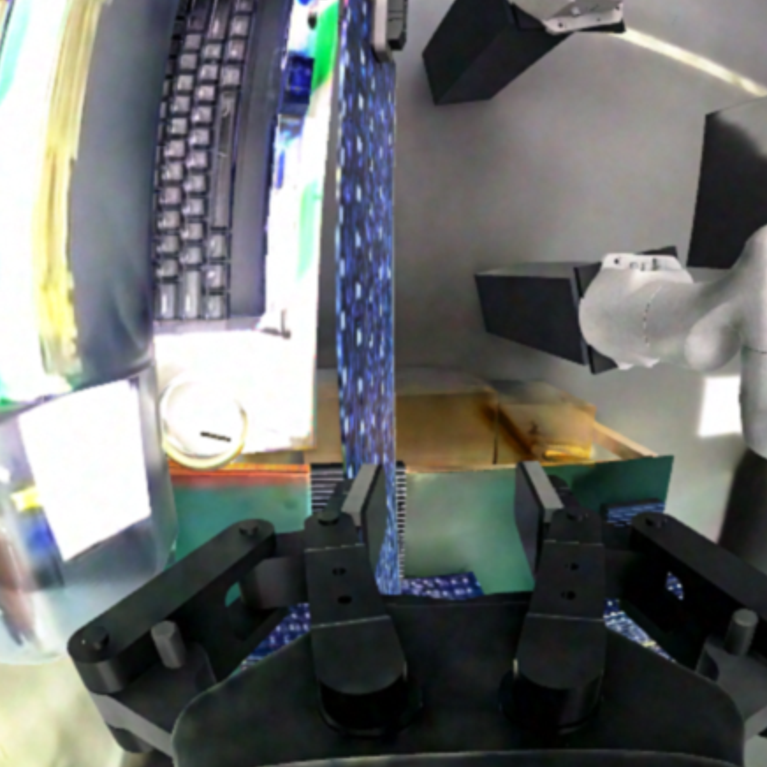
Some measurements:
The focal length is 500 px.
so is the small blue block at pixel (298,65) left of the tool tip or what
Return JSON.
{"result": true}
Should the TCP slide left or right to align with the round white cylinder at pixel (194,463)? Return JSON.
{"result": "left"}
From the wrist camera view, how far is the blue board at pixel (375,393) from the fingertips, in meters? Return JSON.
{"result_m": 0.101}
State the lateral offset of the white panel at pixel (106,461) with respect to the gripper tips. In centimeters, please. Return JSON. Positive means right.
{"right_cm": -20.3}
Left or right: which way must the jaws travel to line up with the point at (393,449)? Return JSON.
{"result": "left"}
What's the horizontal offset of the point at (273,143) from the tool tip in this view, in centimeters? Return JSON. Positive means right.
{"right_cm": -13.9}
